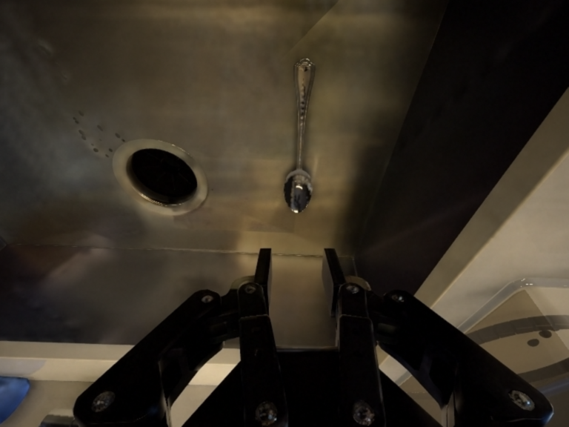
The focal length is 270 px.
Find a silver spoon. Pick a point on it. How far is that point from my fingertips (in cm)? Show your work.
Where the fingertips would meet: pixel (296, 261), depth ≈ 17.0 cm
Silver spoon: pixel (304, 68), depth ≈ 24.5 cm
Ahead = object depth - fingertip depth = 24.5 - 17.0 = 7.5 cm
Right of the fingertips ≈ 1.0 cm
Down from the fingertips ≈ -16.2 cm
Straight-line distance = sqrt(ahead^2 + right^2 + down^2) = sqrt(7.5^2 + 1.0^2 + (-16.2)^2) = 17.9 cm
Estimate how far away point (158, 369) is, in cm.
8.7
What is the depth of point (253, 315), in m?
0.107
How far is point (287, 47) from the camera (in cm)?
23.6
